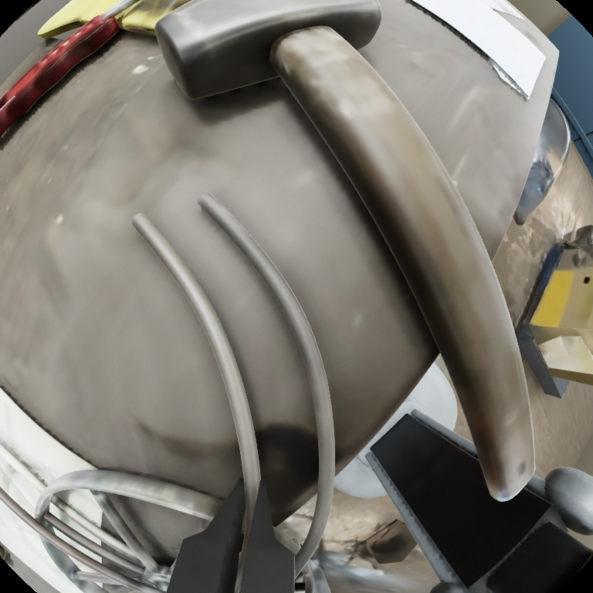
**How far from pixel (572, 274) is the white paper sheet at (525, 90)? I need it in cm. Round it.**
131

**How far from the curved grey rod at (320, 519) is pixel (242, 536)? I need it in cm. Round it.**
5

**How far from the curved metal rod at (202, 301) is the hammer at (374, 127)? I need it in cm. Round it.**
8

**How far from the metal wheel at (111, 481) is pixel (166, 46)? I need it in cm. Round it.**
17

**How far from pixel (123, 91) is pixel (432, 495)? I need it in cm. Round it.**
64

**How far from pixel (265, 519) is pixel (491, 228)? I need it in cm. Round it.**
16

**Tell me the distance from the viewpoint to the hammer at (374, 127). I need it in cm. Round it.**
8

